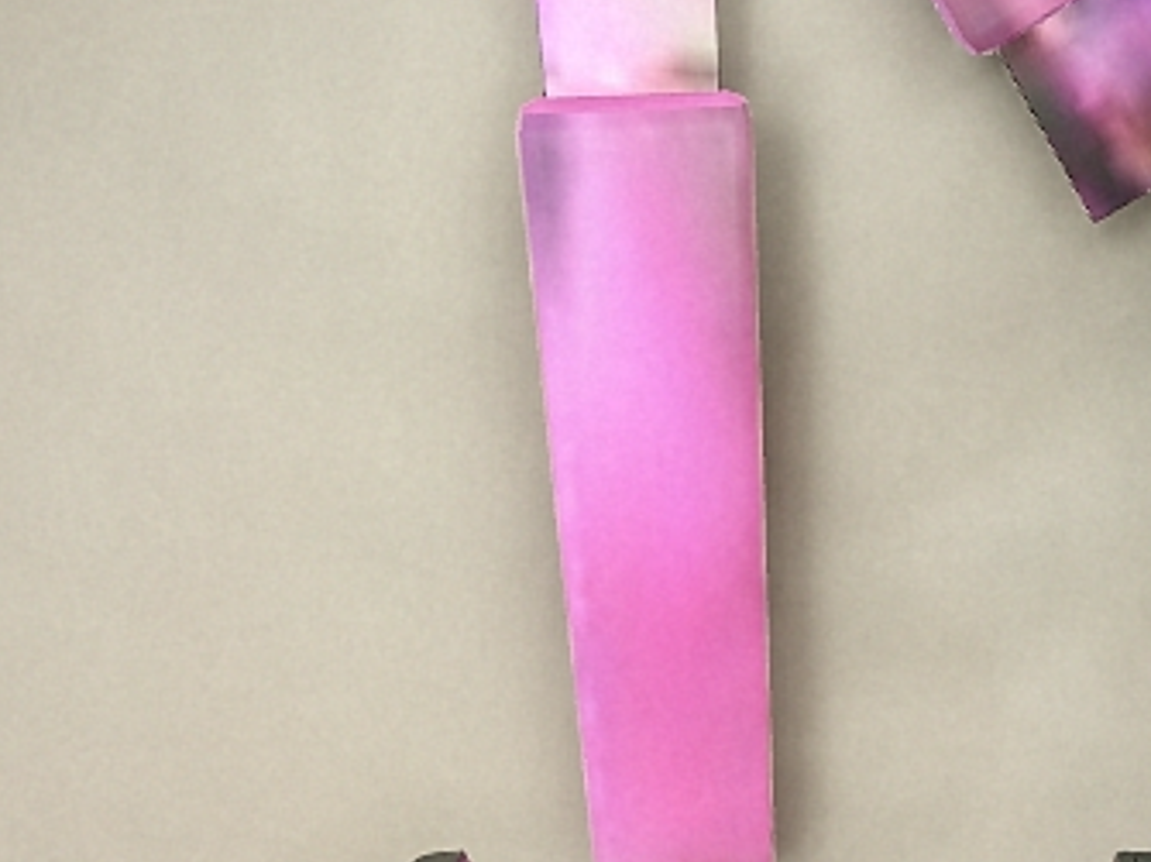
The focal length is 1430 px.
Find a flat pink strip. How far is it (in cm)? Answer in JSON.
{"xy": [627, 66], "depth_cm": 8.9}
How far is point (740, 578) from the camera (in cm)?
10.4
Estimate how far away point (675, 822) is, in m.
0.115
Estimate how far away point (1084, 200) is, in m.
0.095
